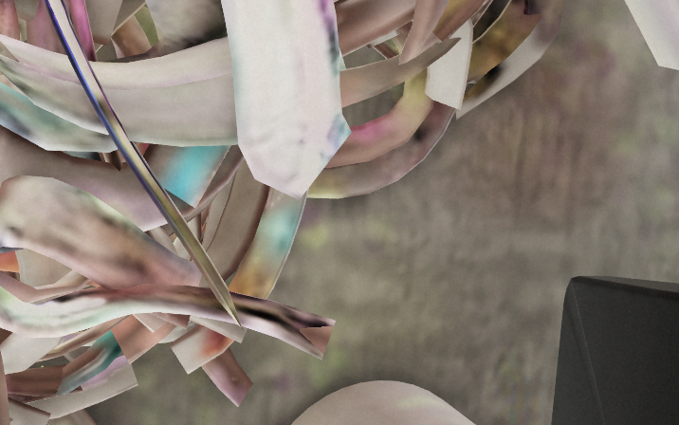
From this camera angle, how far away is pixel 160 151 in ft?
0.497

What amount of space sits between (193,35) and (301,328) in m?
0.042

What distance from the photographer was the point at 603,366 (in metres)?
0.063

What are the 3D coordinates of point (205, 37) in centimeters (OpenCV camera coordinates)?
(-1.8, -2.3, 14.5)

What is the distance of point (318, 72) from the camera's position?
4.81 inches

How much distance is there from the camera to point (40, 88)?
125 millimetres

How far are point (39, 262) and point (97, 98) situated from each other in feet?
0.241

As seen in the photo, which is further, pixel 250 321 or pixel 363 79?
pixel 363 79

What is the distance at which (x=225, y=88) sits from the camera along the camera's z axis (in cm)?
13.8

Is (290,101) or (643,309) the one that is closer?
(643,309)

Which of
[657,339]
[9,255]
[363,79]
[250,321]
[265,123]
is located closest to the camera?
[657,339]

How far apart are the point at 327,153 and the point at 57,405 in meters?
0.143

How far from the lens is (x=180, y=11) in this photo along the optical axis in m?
0.143

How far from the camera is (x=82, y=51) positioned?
0.401 ft

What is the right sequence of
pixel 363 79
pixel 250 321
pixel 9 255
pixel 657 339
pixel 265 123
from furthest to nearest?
pixel 363 79
pixel 9 255
pixel 250 321
pixel 265 123
pixel 657 339

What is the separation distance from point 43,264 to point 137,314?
0.063 feet

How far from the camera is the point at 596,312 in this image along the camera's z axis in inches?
2.55

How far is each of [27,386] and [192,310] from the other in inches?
3.78

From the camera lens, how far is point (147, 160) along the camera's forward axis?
0.152 m

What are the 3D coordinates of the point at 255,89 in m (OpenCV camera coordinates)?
(-0.009, -0.014, 0.121)

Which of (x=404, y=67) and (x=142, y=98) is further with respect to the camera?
(x=404, y=67)

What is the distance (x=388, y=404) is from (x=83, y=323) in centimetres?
17.4

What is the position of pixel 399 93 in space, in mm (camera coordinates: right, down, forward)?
(16, -31, 288)
